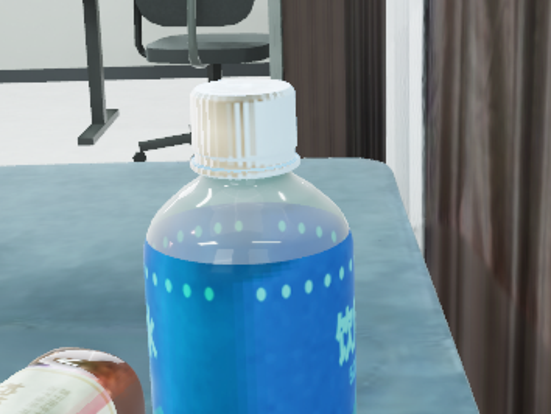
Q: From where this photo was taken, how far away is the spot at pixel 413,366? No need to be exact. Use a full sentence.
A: From where the picture was taken, the spot at pixel 413,366 is about 24 inches away.
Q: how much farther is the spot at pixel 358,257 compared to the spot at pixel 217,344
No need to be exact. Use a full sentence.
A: Depth-wise, the spot at pixel 358,257 exceeds the spot at pixel 217,344 by 20 inches.
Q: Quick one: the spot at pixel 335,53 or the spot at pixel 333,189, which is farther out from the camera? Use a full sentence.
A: Of the spot at pixel 333,189 and the spot at pixel 335,53, the one sitting further away is the spot at pixel 335,53.
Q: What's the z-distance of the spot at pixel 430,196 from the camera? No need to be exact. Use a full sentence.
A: In camera coordinates, the spot at pixel 430,196 has a depth of 46 inches.
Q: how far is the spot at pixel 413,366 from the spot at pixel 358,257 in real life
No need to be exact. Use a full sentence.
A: Measured in 3D, the distance from the spot at pixel 358,257 to the spot at pixel 413,366 is 7 inches.
